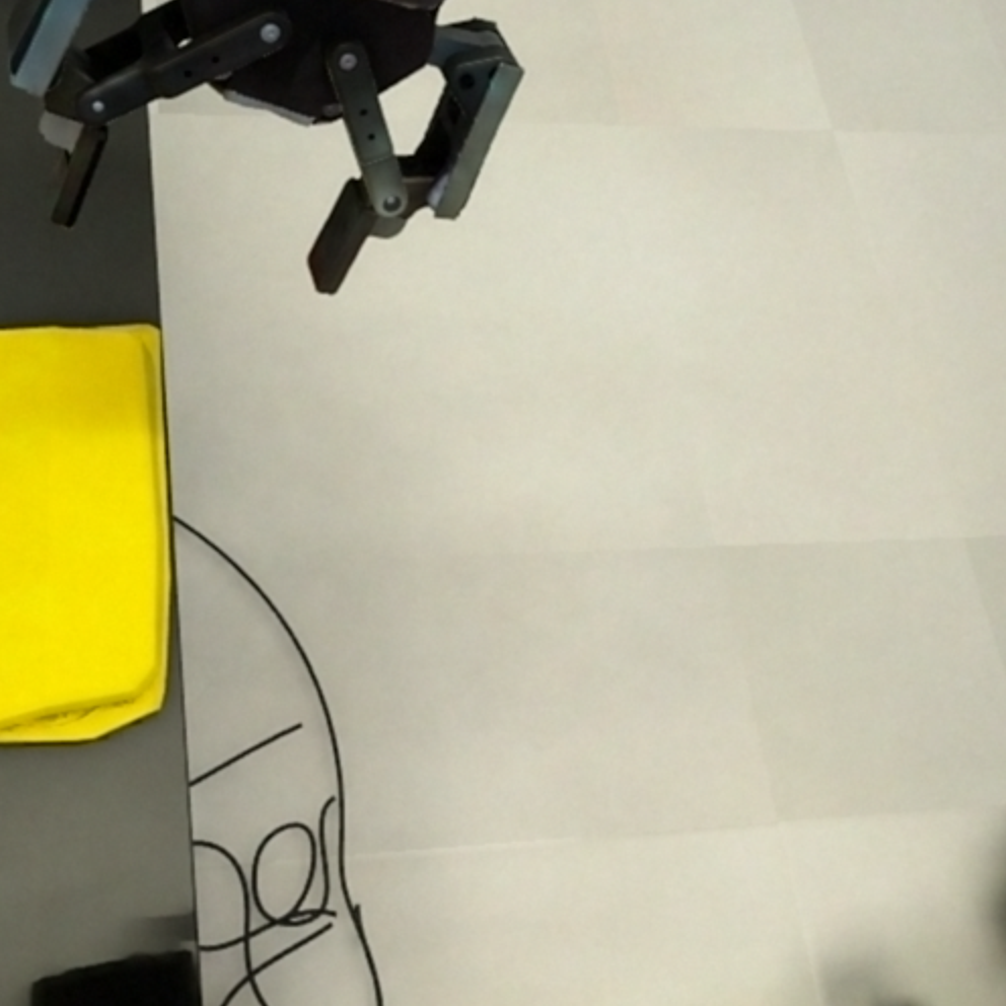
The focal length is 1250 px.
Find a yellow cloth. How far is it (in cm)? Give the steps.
Pixel: (33, 530)
Endpoints: (47, 328), (47, 740)
Apparent size = 740 - 328 = 412 px
True size ≈ 17.6 cm
Depth = focal length · true size / apparent size = 1250 · 17.6 / 412 = 53.4 cm
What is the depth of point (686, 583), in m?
1.358
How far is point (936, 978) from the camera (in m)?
1.207
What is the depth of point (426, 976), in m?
1.141
